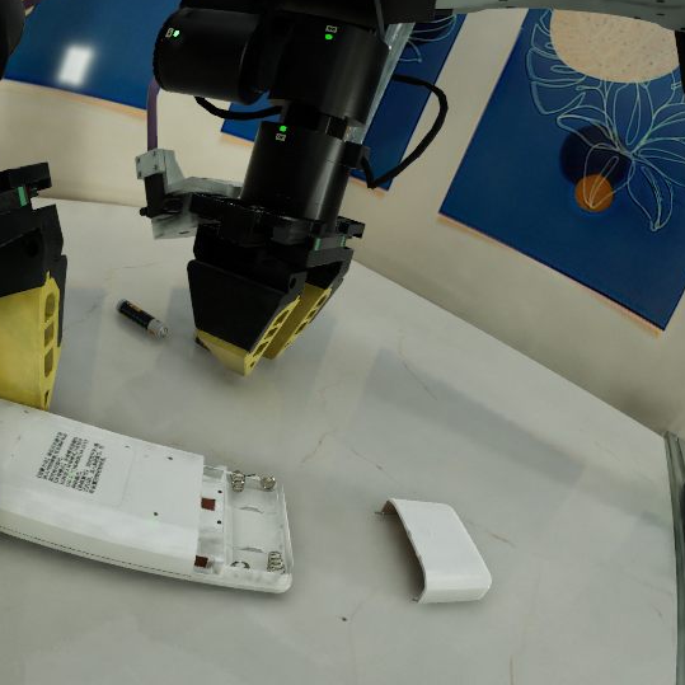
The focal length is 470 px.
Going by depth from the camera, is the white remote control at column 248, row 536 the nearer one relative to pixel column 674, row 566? Yes.
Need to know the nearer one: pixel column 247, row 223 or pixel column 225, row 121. Pixel column 247, row 223.
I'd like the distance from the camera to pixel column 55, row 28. 39cm.
